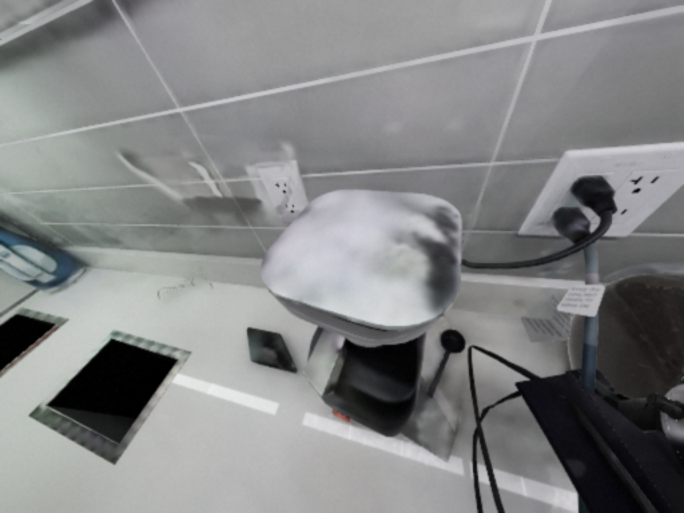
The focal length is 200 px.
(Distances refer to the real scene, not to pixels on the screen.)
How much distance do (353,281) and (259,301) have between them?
50.5 centimetres

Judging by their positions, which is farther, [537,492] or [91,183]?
[91,183]

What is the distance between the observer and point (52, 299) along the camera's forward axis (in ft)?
2.296

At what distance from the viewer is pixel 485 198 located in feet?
0.886

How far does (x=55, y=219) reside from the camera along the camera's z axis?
609 millimetres

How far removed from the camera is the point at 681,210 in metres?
0.229

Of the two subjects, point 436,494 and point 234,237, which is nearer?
point 436,494

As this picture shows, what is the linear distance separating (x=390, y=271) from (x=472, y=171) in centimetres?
22.9

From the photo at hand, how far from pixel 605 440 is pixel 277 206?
1.360 ft

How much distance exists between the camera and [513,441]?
29.1 cm

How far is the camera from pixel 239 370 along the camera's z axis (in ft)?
1.396

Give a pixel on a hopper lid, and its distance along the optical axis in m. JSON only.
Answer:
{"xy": [381, 275], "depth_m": 0.104}

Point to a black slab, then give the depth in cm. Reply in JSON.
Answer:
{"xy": [278, 357], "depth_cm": 41.3}

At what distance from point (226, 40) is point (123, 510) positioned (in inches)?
25.92

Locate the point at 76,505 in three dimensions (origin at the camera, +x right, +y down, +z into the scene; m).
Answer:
(-0.421, 0.396, 0.322)

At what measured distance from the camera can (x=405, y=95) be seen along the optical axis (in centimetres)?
21.3

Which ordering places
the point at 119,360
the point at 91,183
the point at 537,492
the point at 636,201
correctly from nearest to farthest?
the point at 636,201
the point at 537,492
the point at 91,183
the point at 119,360

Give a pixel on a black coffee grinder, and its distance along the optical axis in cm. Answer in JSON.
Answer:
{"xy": [390, 366], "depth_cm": 18.0}

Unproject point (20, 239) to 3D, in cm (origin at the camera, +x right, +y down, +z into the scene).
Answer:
(-103.3, -5.4, 65.0)

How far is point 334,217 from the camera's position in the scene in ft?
0.492
